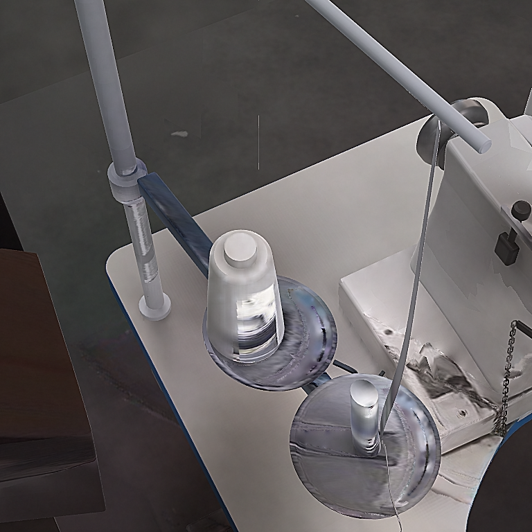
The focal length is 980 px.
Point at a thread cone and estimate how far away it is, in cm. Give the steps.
Location: (247, 277)
Edge pixels: (207, 296), (279, 296)
Apparent span = 279 − 207 = 72 px
Actual span ≈ 5.9 cm
Distance = focal length × actual span ÷ apparent span = 980 × 5.9 ÷ 72 = 80.3 cm
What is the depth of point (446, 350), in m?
1.104
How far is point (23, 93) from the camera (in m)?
2.427
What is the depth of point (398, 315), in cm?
112.9
